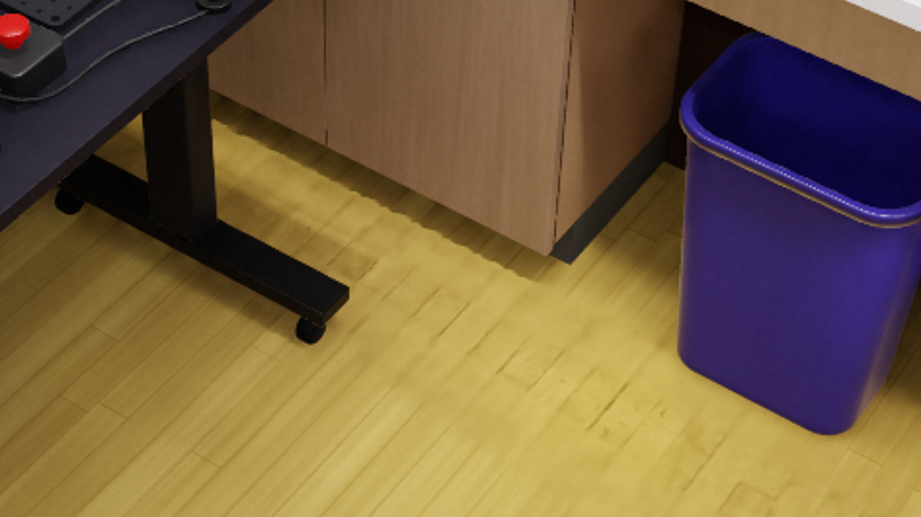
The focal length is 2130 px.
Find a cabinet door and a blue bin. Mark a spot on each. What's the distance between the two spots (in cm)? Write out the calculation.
Cabinet door: at (465, 119), depth ~ 328.7 cm
Blue bin: at (826, 317), depth ~ 304.4 cm
Difference in the image plane ~ 59.3 cm
Depth difference = 328.7 - 304.4 = 24.3 cm
Straight-line distance = sqrt(difference in the image plane**2 + depth difference**2) = sqrt(59.3**2 + 24.3**2) = 64.1 cm
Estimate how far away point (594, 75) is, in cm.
321.5
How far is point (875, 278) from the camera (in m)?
2.959
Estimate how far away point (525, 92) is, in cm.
317.4
